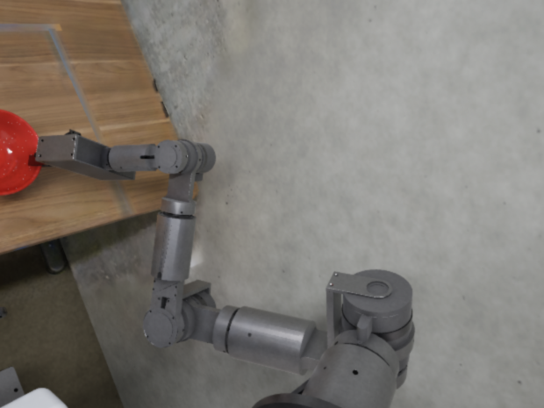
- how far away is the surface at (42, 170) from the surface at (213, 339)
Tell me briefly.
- About 0.524 m.
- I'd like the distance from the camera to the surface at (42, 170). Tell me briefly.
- About 1.142 m.
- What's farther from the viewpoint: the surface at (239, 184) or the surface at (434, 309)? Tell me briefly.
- the surface at (239, 184)
